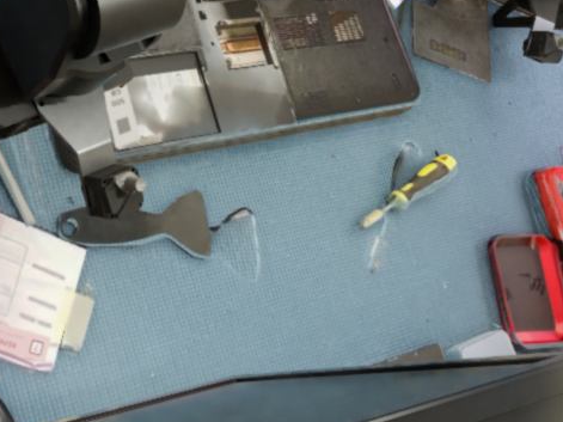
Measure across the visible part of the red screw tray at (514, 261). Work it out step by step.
True size ≈ 10.8 cm
Edges: (516, 234), (544, 347)
Apparent size = √((544 − 516)² + (347 − 234)²) = 116 px
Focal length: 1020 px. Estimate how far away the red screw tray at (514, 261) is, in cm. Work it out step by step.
Distance = focal length × true size / apparent size = 1020 × 10.8 / 116 = 95.0 cm
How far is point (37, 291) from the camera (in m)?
0.733
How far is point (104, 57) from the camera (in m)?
0.563
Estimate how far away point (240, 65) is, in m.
0.873
